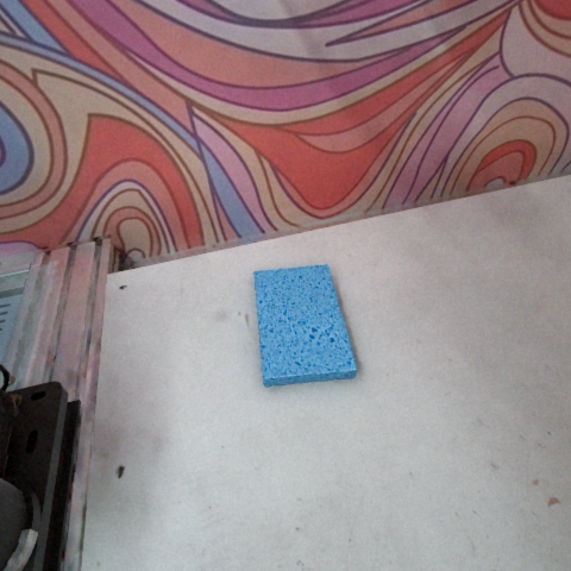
distance from camera to the blue cleaning sponge at (301, 311)?
0.342 m

Say whether the point at (56, 547) sits closer to the lens than the point at (98, 105) does.
Yes

Give the depth of the point at (4, 537) relative to the camera.
0.198 m

Are the camera and the point at (525, 407) separated by more than 0.2 m?
Yes

Say which is nearer to the lens: the point at (267, 85) or the point at (19, 67).
The point at (19, 67)

